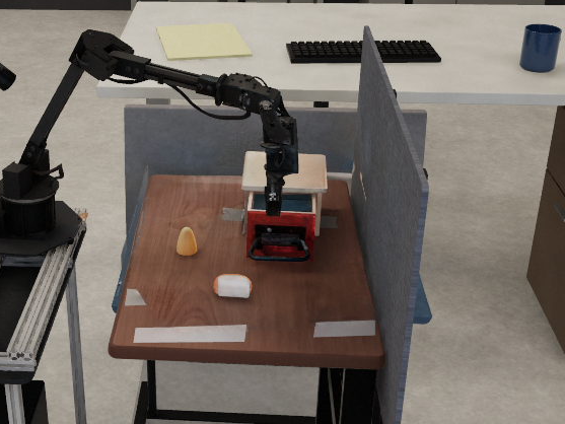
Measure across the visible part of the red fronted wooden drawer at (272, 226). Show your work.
Real span ≈ 11.1 cm
Opposite edges: (246, 226), (315, 228)
Apparent span = √((315 − 246)² + (228 − 226)²) = 69 px
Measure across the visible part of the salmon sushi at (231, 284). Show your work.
Real span ≈ 6.0 cm
Opposite edges: (213, 284), (251, 286)
Apparent span = √((251 − 213)² + (286 − 284)²) = 38 px
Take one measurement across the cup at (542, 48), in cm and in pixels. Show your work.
Real span ≈ 7.8 cm
Opposite edges: (522, 45), (557, 51)
Apparent span = √((557 − 522)² + (51 − 45)²) = 36 px
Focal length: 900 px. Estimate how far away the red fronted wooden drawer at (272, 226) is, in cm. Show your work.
Depth = focal length × real span / apparent span = 900 × 11.1 / 69 = 144.8 cm
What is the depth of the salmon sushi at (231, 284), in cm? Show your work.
Depth = focal length × real span / apparent span = 900 × 6.0 / 38 = 142.1 cm
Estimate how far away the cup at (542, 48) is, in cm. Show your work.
Depth = focal length × real span / apparent span = 900 × 7.8 / 36 = 195.0 cm
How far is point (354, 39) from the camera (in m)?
2.355
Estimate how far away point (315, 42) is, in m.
2.268
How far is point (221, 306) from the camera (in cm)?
137.8
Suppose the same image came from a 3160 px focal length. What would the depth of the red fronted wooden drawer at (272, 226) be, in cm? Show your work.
Depth = focal length × real span / apparent span = 3160 × 11.1 / 69 = 508.3 cm
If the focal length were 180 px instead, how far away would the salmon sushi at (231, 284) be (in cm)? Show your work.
Depth = focal length × real span / apparent span = 180 × 6.0 / 38 = 28.4 cm
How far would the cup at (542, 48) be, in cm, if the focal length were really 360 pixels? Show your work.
Depth = focal length × real span / apparent span = 360 × 7.8 / 36 = 78.0 cm
